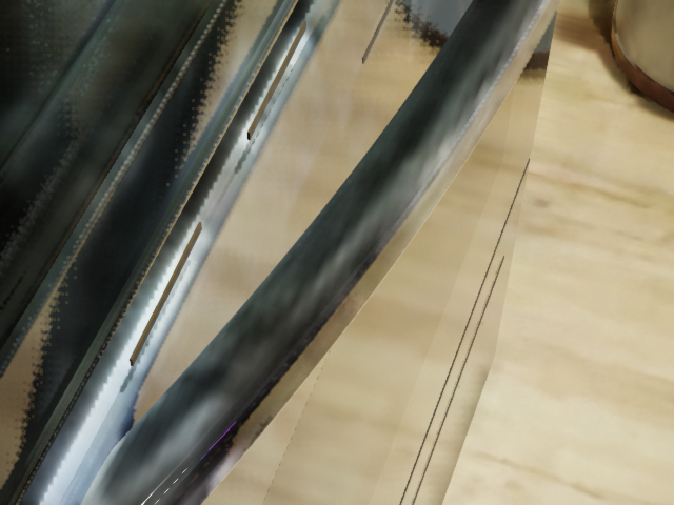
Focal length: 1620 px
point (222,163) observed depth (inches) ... 17.5
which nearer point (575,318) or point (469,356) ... point (469,356)
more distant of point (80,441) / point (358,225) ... point (358,225)
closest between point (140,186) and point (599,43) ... point (140,186)
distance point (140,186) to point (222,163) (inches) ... 3.0
